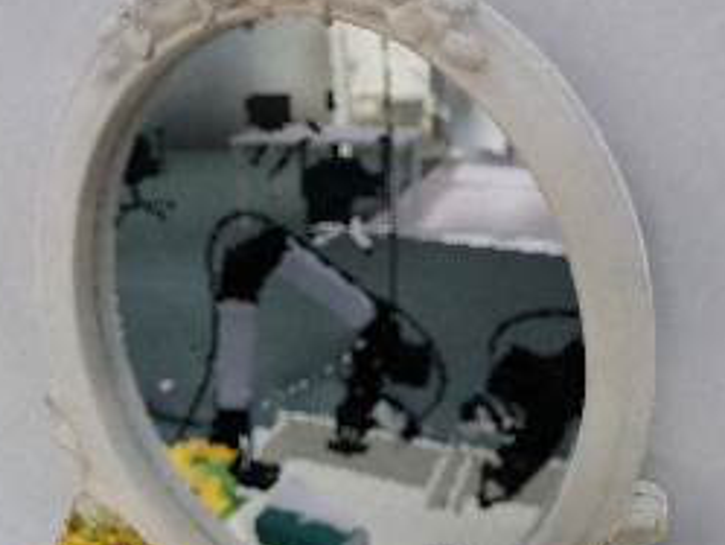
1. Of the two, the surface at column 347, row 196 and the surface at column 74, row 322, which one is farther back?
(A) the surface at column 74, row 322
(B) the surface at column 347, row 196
(A)
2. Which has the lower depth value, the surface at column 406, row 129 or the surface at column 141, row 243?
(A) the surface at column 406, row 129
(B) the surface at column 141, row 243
(A)
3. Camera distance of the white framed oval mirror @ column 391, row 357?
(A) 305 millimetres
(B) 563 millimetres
(B)
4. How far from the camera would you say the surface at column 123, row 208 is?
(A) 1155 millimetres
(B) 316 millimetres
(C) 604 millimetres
(C)
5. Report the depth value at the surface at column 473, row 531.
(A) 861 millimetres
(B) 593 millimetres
(B)
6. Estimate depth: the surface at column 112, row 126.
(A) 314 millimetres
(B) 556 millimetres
(B)
